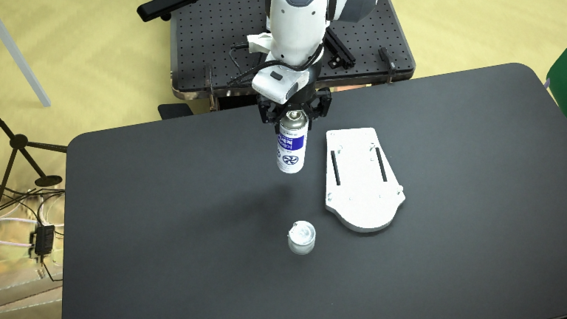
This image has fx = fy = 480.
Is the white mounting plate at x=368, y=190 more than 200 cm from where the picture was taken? No.
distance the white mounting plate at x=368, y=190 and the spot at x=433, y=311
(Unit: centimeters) The distance is about 29.6 cm.
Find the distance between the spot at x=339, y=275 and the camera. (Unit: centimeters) 102.4 cm from the camera.
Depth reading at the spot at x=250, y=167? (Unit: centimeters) Roughly 117.0 cm from the viewpoint.
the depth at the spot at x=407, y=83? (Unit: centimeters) Roughly 132.8 cm.
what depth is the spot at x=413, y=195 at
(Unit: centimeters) The camera is 113.3 cm from the spot at x=413, y=195.
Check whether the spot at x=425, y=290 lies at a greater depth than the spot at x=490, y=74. No.
